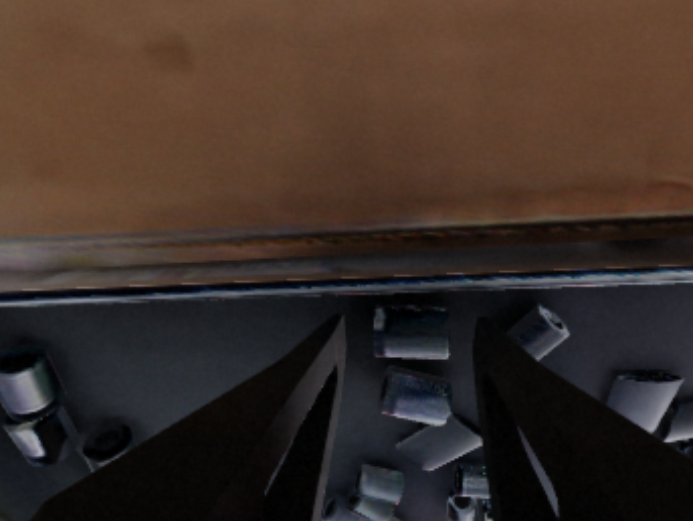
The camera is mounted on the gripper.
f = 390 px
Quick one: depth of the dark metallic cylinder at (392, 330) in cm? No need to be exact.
11 centimetres.
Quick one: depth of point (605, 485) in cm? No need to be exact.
4 centimetres.
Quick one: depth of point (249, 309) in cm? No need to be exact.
13 centimetres.
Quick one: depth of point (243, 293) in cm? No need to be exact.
9 centimetres.
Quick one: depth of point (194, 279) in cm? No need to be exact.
11 centimetres.
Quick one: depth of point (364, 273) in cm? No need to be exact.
10 centimetres.
